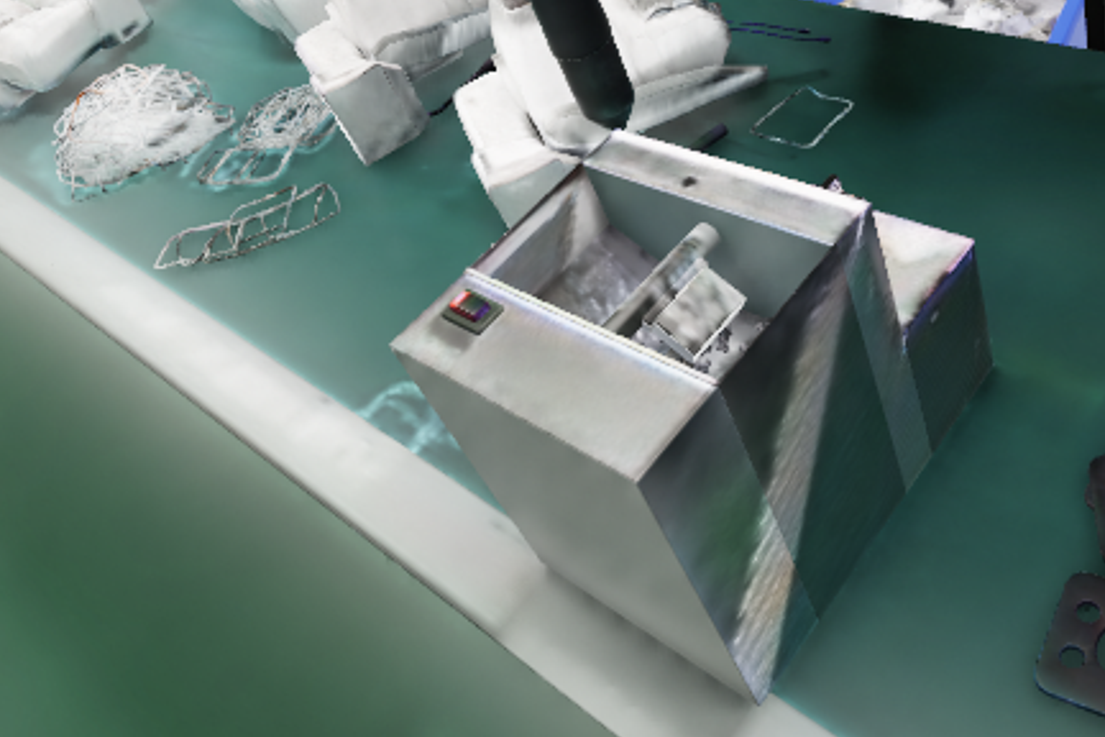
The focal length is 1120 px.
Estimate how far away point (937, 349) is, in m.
0.471
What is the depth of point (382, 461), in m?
0.587
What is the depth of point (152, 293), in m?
0.763
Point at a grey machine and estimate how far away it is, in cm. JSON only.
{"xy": [697, 523], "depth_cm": 36.7}
